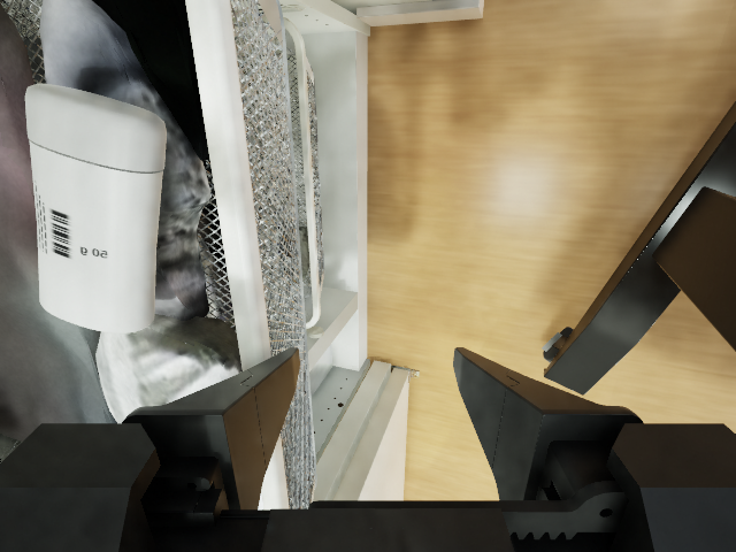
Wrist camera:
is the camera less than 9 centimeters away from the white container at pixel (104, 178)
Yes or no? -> No.
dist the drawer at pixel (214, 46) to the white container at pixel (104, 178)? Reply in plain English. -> They're about 9.2 centimeters apart.
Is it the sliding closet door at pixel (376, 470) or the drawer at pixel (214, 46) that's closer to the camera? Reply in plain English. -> It's the drawer.
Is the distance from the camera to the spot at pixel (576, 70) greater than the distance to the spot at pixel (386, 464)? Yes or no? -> No.
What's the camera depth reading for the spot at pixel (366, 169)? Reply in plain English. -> Estimated at 74.0 centimeters.
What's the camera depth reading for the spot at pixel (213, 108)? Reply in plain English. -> I'd say 11.7 centimeters.
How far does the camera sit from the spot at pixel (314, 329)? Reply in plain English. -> Its depth is about 64.7 centimeters.
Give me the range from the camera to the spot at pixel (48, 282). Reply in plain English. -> The camera is 19.0 centimeters from the spot at pixel (48, 282).
